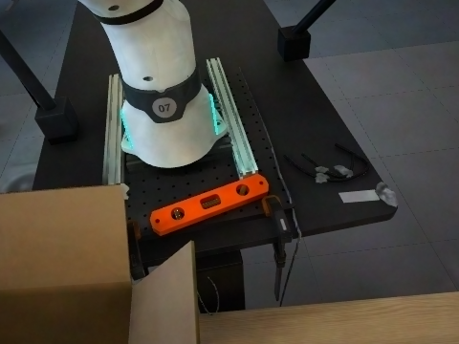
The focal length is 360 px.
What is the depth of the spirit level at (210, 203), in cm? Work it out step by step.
Actual size ≈ 19.3 cm
Edges: (152, 225), (267, 182)
Size in the image = √((267 − 152)² + (225 − 182)²) = 123 px
Depth = focal length × actual size ÷ size in the image = 360 × 19.3 ÷ 123 = 56.5 cm
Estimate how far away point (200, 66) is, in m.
0.886
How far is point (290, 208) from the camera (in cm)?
55.8
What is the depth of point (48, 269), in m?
0.364
